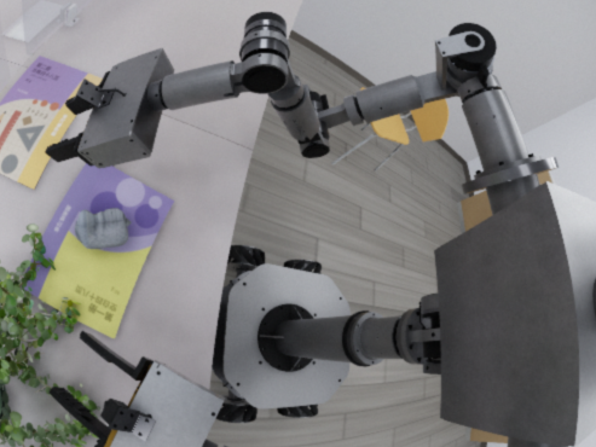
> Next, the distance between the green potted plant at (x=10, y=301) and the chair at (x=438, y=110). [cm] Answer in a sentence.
The distance from the green potted plant at (x=10, y=301) to the chair at (x=438, y=110) is 198.9 centimeters.
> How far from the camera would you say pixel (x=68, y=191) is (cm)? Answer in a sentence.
In camera coordinates, pixel (x=68, y=191) has a depth of 36.9 centimeters.
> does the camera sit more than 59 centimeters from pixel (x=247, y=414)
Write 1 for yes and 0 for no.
1
